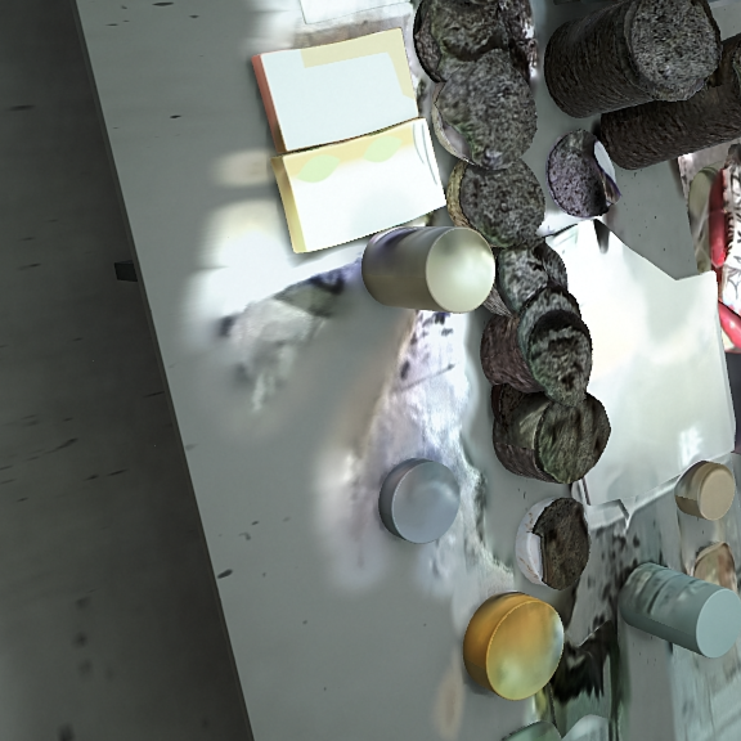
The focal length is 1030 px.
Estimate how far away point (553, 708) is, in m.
2.386
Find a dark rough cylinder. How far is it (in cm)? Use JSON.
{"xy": [569, 45], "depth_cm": 209.6}
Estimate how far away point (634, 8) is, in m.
1.927
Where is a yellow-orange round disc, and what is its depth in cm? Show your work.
Location: (520, 622)
Opposite edges: (490, 690), (536, 598)
Span in the image = sqrt((536 - 490)^2 + (690 - 598)^2) = 103 px
Actual span ≈ 21.5 cm
Distance from the camera = focal length * actual span / span in the image = 1030 * 21.5 / 103 = 215.0 cm
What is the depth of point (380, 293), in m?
1.947
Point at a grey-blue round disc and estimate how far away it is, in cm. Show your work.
Location: (417, 497)
Opposite edges: (406, 540), (432, 460)
Span in the image = sqrt((432 - 406)^2 + (540 - 460)^2) = 84 px
Actual span ≈ 16.6 cm
Distance from the camera = focal length * actual span / span in the image = 1030 * 16.6 / 84 = 203.5 cm
